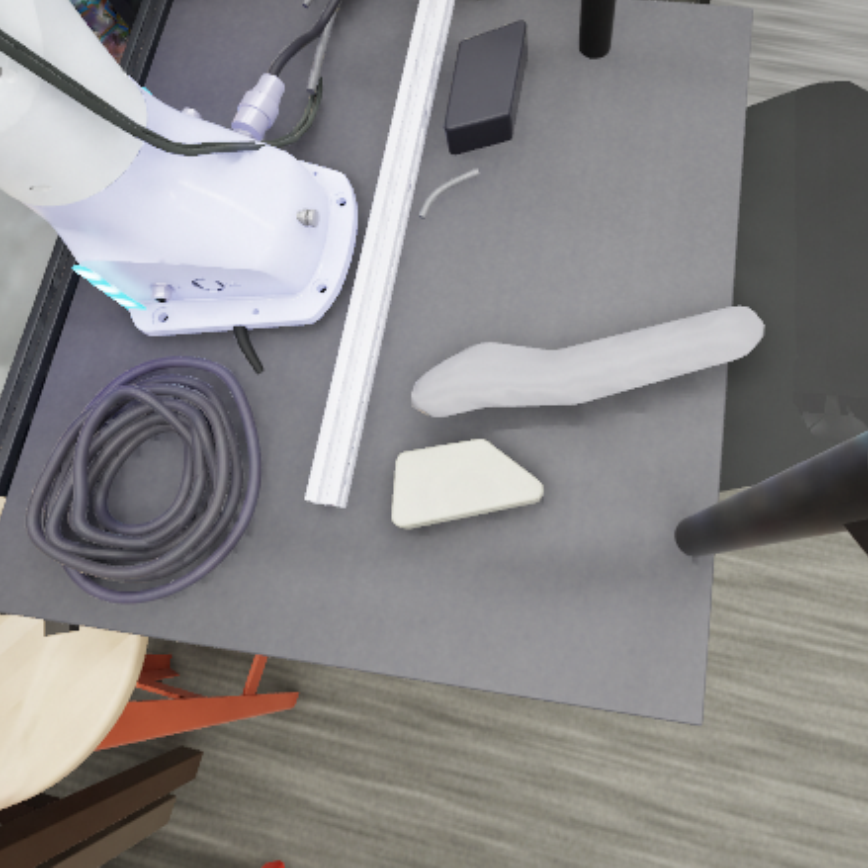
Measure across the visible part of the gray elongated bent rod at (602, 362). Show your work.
Actual span: about 25.9 cm
Edges: (413, 390), (761, 339)
Span in the image = sqrt((761 - 413)^2 + (390 - 339)^2) = 352 px
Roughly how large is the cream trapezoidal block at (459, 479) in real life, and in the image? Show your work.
Actual span: about 9.6 cm
Edges: (393, 493), (521, 467)
Span in the image = sqrt((521 - 393)^2 + (493 - 467)^2) = 131 px
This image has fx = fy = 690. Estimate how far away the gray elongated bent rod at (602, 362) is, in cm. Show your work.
Distance = focal length * actual span / span in the image = 690 * 25.9 / 352 = 50.8 cm
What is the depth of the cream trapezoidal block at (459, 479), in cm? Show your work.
Distance = focal length * actual span / span in the image = 690 * 9.6 / 131 = 50.6 cm
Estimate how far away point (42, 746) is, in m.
0.699
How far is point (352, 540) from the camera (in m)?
0.527
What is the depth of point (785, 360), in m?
0.553
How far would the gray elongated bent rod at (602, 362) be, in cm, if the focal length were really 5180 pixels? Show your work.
Distance = focal length * actual span / span in the image = 5180 * 25.9 / 352 = 381.1 cm
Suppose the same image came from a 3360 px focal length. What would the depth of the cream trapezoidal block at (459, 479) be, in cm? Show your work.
Distance = focal length * actual span / span in the image = 3360 * 9.6 / 131 = 246.2 cm
